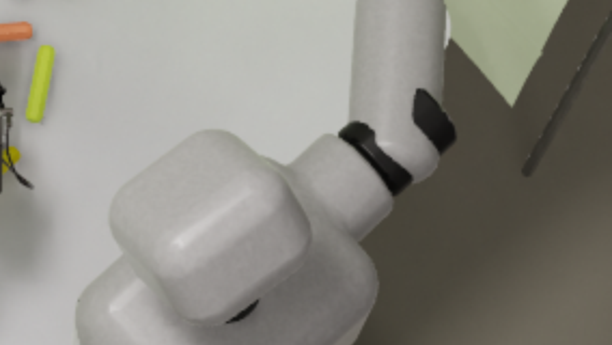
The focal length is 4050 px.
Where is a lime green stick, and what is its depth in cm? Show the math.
Position in the image: (46, 57)
Edges: (33, 122), (47, 45)
Apparent span = sqrt((47 - 33)^2 + (122 - 45)^2) = 78 px
True span ≈ 8.6 cm
Distance from the camera = focal length * true span / apparent span = 4050 * 8.6 / 78 = 446.5 cm
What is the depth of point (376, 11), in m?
3.932
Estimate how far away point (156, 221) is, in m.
3.623
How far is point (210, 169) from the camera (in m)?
3.644
